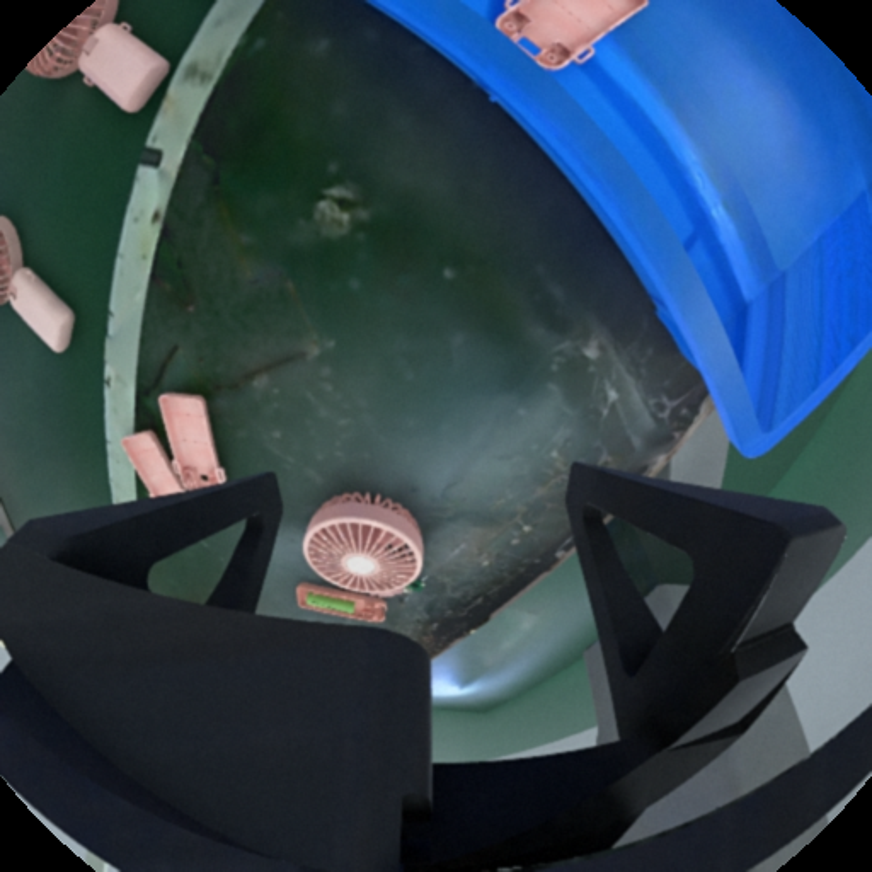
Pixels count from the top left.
fingertips—the spot at (24, 310) distance?
1) 38 centimetres
2) 19 centimetres
3) 10 centimetres
Answer: 1)
Using the camera on my hand, how far up or down is the spot at (135, 133) from where I point?
1) up 19 centimetres
2) down 19 centimetres
Answer: 1)
The gripper needs to line up with the spot at (135, 133); what side-to-side move does that take?
1) left 20 centimetres
2) right 20 centimetres
Answer: 1)
How far are the pincers' tips from the spot at (205, 467)?
1) 52 centimetres
2) 25 centimetres
Answer: 2)
Determine the axial distance between the fingertips and the spot at (135, 133).
1) 12 centimetres
2) 17 centimetres
Answer: 1)
